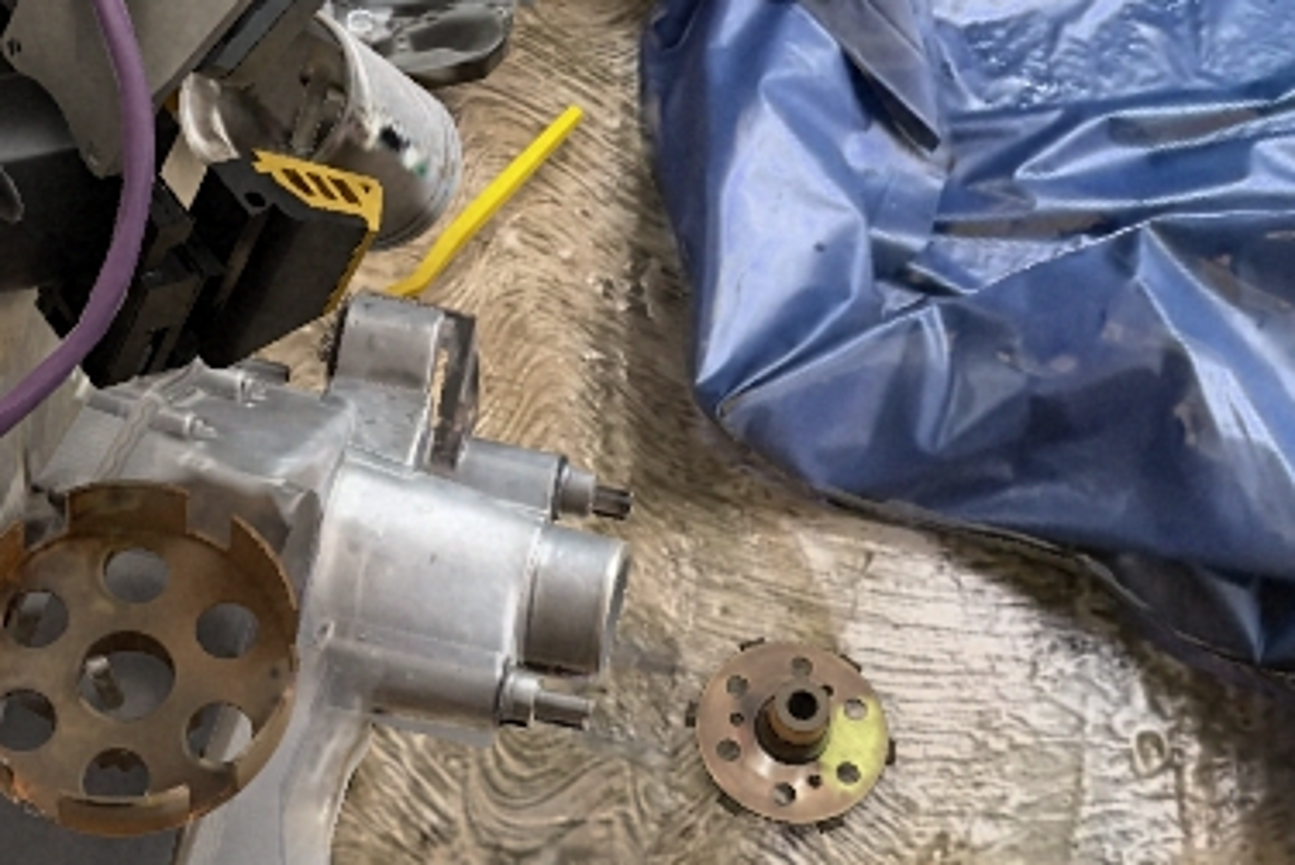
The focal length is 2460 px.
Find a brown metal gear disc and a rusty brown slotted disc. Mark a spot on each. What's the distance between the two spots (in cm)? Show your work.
Brown metal gear disc: pixel (776, 701), depth ~ 118.1 cm
Rusty brown slotted disc: pixel (60, 566), depth ~ 77.1 cm
Gap across the image ~ 27.7 cm
Depth gap = 118.1 - 77.1 = 41.0 cm
Total distance = sqrt(gap across the image**2 + depth gap**2) = sqrt(27.7**2 + 41.0**2) = 49.5 cm
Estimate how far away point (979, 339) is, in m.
1.24
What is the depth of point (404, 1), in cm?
136.2
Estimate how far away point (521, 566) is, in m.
0.92
